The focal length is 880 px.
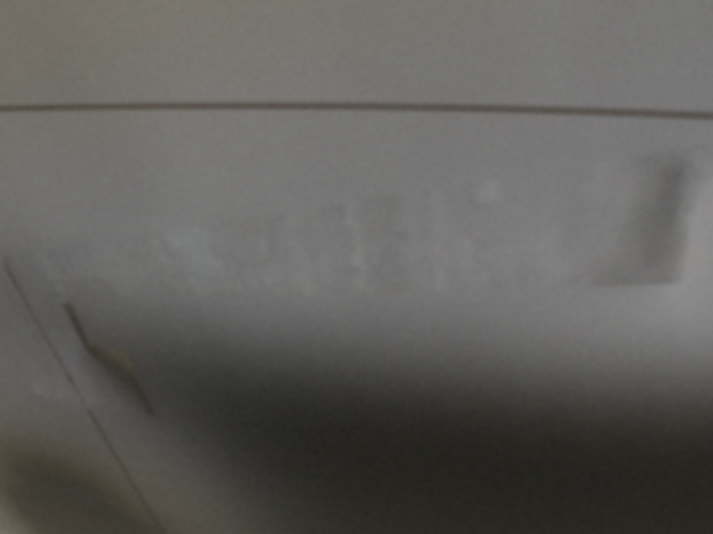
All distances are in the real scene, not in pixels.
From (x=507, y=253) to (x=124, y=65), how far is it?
14.5 centimetres

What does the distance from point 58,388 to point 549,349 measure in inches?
10.52

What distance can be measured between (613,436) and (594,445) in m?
0.01

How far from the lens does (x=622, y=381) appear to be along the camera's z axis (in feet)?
1.09

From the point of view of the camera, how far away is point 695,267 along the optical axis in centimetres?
28.3

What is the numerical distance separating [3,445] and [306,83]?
0.38 m

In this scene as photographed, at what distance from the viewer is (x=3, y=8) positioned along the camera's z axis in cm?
27.6

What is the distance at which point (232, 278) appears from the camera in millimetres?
348

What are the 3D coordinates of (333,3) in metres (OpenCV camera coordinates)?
(-0.006, -0.076, 0.247)

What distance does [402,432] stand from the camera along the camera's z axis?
1.295 ft

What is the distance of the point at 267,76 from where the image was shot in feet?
0.89

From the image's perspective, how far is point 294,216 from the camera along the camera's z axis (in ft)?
1.03

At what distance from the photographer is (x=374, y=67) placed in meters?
0.26

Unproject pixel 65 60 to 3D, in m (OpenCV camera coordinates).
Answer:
(-0.100, -0.072, 0.287)

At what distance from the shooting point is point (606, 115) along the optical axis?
25.2cm

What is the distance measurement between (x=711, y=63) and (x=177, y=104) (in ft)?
0.56

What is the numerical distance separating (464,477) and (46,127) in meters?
0.25

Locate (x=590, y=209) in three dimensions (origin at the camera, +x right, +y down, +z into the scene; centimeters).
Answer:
(7.6, -1.8, 27.8)
